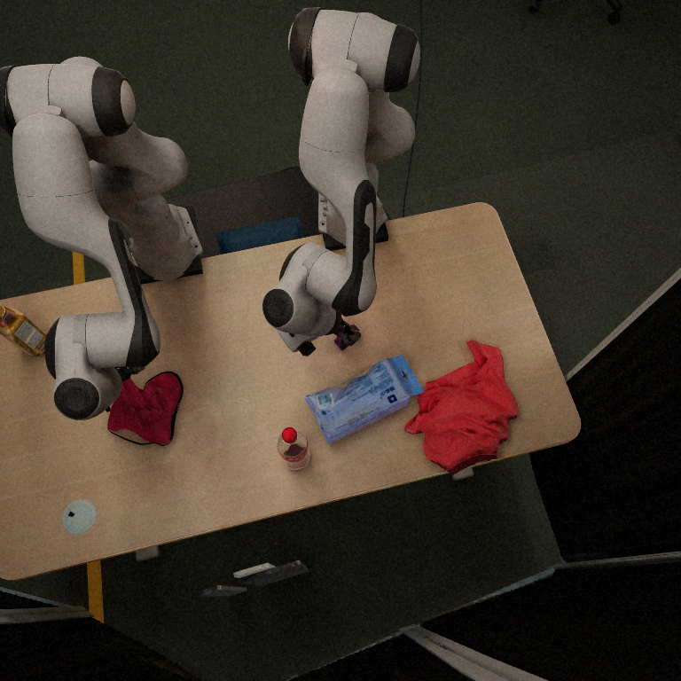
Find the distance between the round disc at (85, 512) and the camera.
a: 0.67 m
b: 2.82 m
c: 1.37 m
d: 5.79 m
c: 1.37 m
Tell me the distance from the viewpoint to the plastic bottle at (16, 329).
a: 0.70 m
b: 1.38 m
b: 1.38 m
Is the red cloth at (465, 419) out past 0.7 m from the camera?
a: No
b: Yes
b: Yes
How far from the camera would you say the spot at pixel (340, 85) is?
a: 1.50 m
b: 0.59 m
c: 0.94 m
c: 0.94 m
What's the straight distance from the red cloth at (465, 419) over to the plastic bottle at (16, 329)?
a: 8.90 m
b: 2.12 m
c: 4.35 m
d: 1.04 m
d: 1.04 m
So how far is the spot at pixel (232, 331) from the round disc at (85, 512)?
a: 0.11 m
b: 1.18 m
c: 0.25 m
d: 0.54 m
d: 0.54 m
